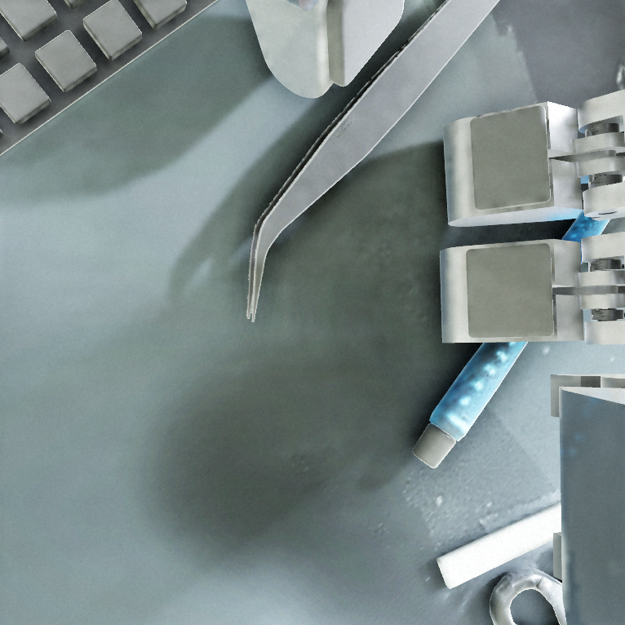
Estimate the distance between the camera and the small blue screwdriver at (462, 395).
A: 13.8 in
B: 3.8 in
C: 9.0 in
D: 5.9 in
D: 5.9 in
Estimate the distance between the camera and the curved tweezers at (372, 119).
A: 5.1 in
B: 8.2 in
A: 5.1 in
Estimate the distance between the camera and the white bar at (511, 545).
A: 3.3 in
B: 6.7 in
B: 6.7 in
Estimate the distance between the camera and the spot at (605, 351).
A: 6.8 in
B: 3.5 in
A: 6.8 in
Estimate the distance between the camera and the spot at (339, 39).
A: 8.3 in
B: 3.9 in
B: 3.9 in
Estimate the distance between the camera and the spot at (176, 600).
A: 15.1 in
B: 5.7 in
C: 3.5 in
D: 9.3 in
B: 5.7 in
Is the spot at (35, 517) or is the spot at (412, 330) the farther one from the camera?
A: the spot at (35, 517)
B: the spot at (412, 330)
B: the spot at (412, 330)
